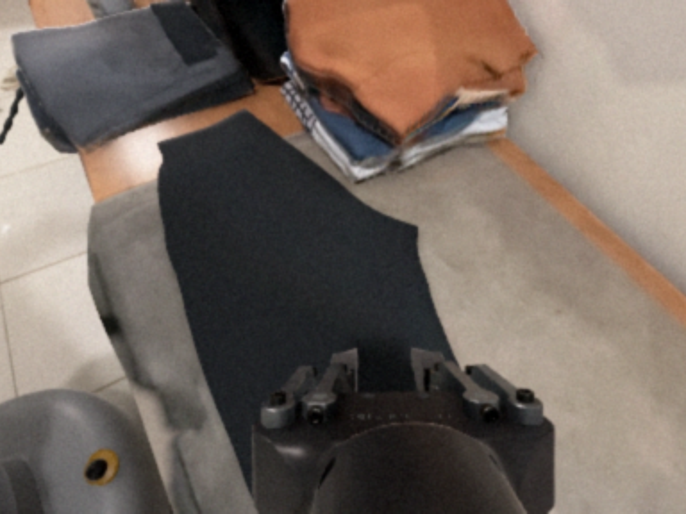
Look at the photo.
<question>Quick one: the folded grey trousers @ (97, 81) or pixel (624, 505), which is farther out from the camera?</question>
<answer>folded grey trousers @ (97, 81)</answer>
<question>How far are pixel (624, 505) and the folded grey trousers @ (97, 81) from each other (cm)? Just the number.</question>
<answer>63.0</answer>
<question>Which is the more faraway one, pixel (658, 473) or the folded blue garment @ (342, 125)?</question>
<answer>folded blue garment @ (342, 125)</answer>
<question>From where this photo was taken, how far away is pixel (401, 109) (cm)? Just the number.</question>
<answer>33.3</answer>
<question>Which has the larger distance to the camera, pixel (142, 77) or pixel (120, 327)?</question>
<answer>pixel (142, 77)</answer>
